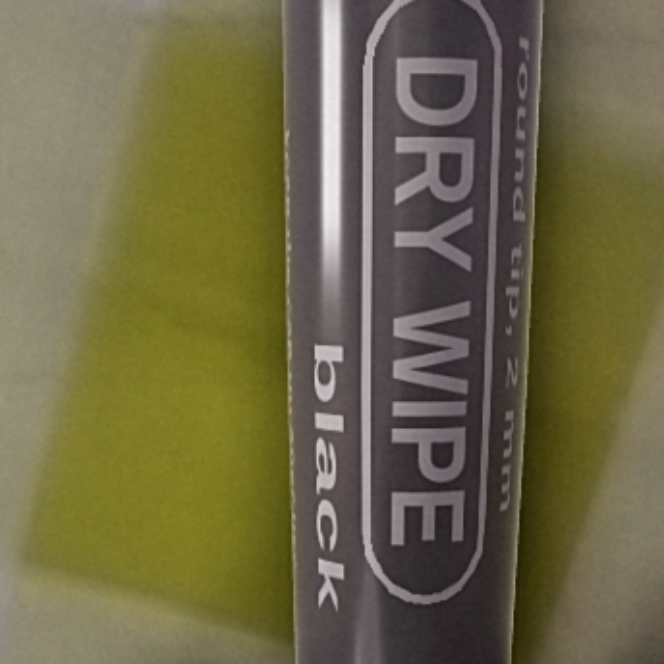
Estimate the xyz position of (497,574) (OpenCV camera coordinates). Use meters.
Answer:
(0.013, 0.020, 0.075)

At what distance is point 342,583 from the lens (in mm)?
74

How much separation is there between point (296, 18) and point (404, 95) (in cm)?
1.1

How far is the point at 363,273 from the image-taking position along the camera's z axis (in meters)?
0.07

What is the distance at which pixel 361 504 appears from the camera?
72 mm

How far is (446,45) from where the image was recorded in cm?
7.0

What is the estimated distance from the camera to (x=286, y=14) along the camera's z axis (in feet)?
0.25

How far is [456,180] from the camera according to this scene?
0.07 meters

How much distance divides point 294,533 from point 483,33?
4.1 centimetres

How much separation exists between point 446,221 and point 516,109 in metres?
0.01

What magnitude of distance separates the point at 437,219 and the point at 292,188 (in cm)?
1.3

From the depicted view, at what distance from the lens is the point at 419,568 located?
72 millimetres

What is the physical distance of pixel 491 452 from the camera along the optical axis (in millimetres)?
73

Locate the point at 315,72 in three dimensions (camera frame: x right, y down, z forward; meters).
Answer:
(-0.001, -0.019, 0.073)

